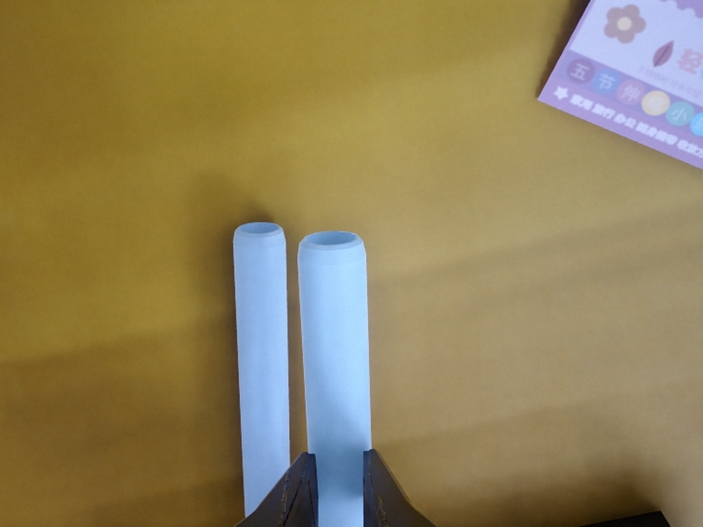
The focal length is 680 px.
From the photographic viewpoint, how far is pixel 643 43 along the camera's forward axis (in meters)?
0.158

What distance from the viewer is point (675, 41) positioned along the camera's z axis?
15.8 centimetres

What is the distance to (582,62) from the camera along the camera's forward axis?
0.529 ft

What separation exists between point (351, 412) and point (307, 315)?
0.073ft

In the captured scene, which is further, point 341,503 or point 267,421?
point 267,421

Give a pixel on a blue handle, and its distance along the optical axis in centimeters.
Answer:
(258, 322), 17.4 centimeters

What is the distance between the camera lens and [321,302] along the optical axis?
0.130 meters

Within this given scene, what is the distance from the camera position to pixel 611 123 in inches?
6.60

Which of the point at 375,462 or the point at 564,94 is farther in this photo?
the point at 564,94

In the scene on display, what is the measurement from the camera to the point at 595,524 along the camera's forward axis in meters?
0.213

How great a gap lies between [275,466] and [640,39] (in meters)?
0.144

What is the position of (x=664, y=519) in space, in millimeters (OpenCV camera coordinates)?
(96, 78, 208)

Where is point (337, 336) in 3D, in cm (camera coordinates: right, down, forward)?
(-0.3, 1.4, 13.2)

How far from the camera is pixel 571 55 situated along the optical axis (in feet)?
0.527

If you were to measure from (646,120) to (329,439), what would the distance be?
108 mm

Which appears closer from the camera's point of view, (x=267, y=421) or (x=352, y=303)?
(x=352, y=303)

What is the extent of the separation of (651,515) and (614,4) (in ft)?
0.497

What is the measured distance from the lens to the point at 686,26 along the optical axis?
15.6cm
